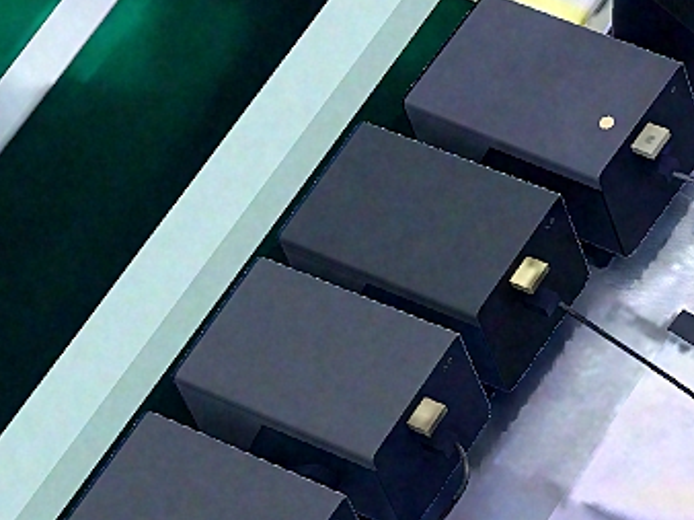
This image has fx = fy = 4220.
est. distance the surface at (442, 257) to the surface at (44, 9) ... 0.55 metres
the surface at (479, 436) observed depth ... 3.80 metres
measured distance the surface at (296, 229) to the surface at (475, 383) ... 0.22 metres
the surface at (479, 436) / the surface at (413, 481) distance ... 0.16 metres
